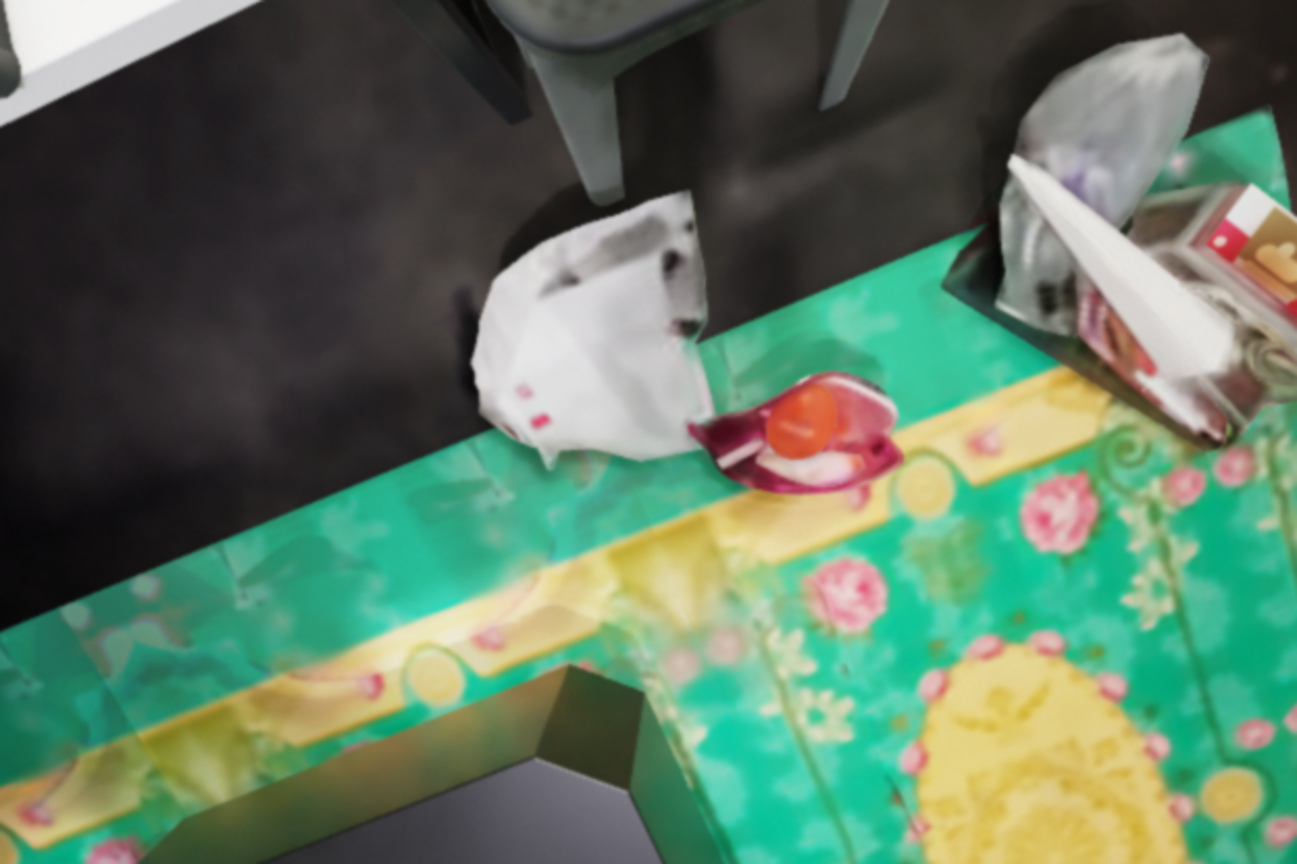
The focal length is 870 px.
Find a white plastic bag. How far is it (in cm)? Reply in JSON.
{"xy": [608, 361], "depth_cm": 80.0}
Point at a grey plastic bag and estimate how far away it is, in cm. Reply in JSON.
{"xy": [1094, 125], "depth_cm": 71.5}
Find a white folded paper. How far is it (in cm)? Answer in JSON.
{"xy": [1175, 336], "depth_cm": 79.1}
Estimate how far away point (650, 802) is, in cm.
80.7
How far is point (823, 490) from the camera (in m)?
0.897
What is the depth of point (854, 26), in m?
0.638
